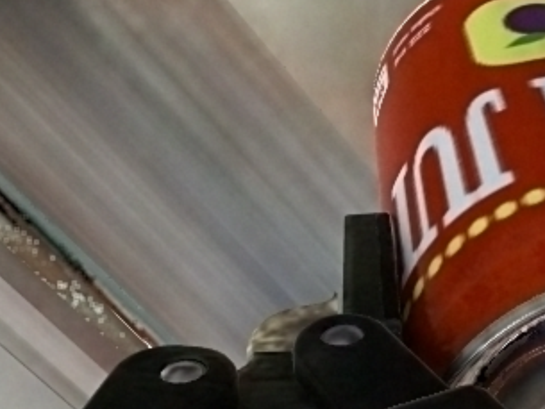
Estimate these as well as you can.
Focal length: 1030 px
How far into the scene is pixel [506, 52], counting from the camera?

160 mm

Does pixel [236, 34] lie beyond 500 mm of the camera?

no

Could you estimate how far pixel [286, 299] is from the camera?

377 mm

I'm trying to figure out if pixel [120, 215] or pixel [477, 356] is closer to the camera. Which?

pixel [477, 356]

